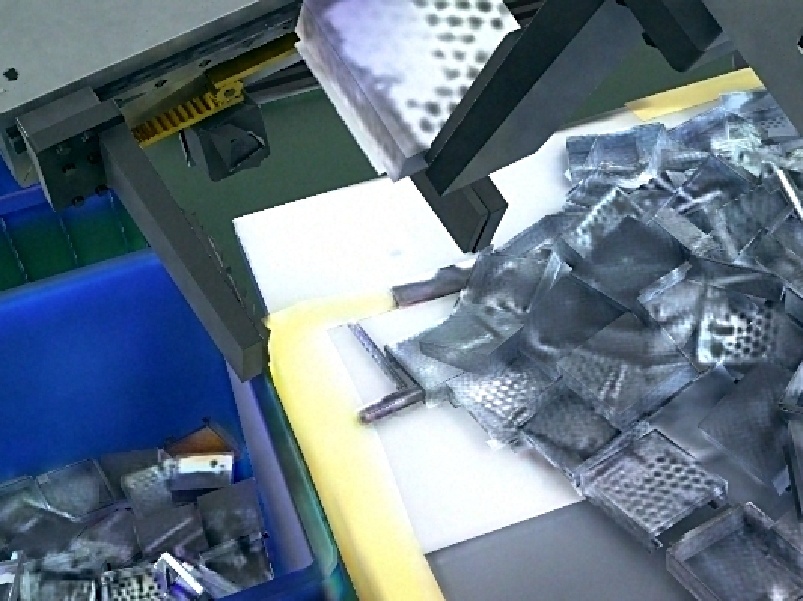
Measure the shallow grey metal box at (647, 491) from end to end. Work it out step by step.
Actual size ~ 4.4 cm
Edges: (608, 518), (697, 459)
Size in pixels = sqrt((697 - 608)**2 + (518 - 459)**2) = 107 px
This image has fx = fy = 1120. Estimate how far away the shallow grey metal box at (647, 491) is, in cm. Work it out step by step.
Distance from the camera = focal length * actual size / size in pixels = 1120 * 4.4 / 107 = 46.1 cm
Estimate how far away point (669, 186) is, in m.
0.57
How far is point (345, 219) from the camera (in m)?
0.68
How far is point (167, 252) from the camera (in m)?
0.33
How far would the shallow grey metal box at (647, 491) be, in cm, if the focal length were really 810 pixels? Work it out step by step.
Distance from the camera = focal length * actual size / size in pixels = 810 * 4.4 / 107 = 33.3 cm
